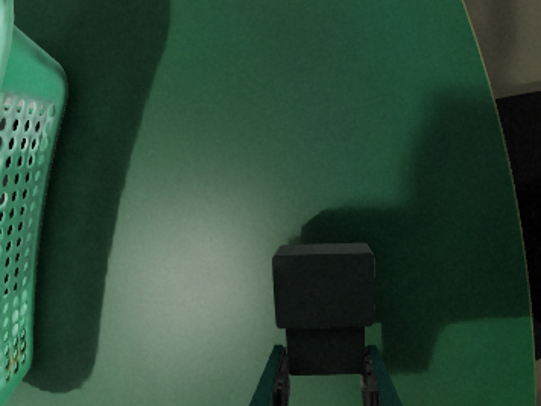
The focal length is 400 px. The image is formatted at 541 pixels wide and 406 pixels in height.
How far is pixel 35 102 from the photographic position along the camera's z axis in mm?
201

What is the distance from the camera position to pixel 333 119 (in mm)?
224

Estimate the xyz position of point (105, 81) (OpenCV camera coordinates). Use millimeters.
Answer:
(-108, -81, 241)

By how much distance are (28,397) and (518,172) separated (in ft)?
2.30

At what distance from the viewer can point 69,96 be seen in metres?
0.25

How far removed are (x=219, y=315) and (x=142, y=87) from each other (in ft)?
0.49

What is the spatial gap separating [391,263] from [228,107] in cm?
13.2

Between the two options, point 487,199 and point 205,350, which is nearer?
point 487,199

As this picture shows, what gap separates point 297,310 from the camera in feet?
0.58

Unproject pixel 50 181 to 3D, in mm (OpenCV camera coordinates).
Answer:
(-152, -19, 251)

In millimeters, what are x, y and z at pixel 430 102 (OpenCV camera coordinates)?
(91, -61, 216)

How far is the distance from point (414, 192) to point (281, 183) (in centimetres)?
7.6

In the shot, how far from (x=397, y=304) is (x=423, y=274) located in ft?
0.08

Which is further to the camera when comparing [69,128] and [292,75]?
[69,128]

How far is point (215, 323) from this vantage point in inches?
9.51

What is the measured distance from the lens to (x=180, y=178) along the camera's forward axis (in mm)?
238

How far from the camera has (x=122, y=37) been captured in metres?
0.24

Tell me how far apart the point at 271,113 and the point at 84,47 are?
5.50 inches

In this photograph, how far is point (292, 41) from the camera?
0.22 meters

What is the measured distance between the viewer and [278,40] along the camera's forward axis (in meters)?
0.23

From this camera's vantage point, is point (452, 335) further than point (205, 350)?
No
